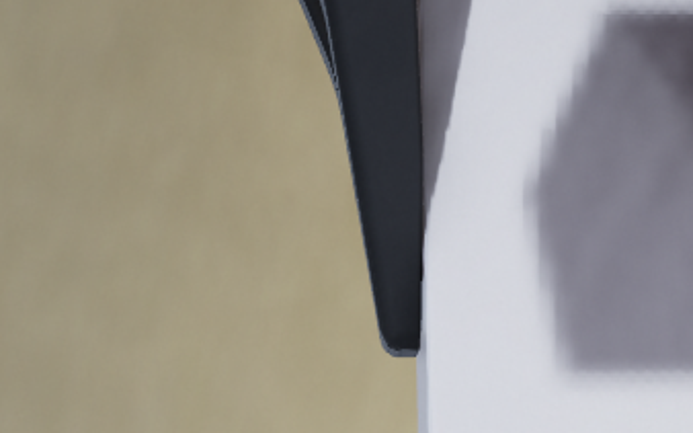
The distance from the camera to the spot at pixel [335, 214] comes out to 275 mm.
Of the spot at pixel [671, 315] and the spot at pixel [267, 337], the one with the larger depth is the spot at pixel [267, 337].
From the lens, the spot at pixel [390, 360] is about 263 mm away.
Along the camera's viewing axis, the spot at pixel [372, 368] is 262 mm out.
